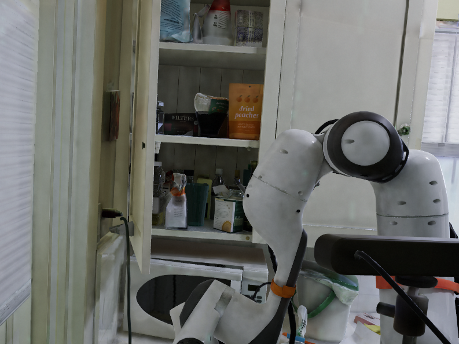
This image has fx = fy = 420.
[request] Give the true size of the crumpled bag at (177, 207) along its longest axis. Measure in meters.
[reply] 0.2 meters
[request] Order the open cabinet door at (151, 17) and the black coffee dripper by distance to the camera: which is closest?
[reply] the open cabinet door
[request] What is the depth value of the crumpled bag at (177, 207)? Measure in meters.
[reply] 1.4 meters
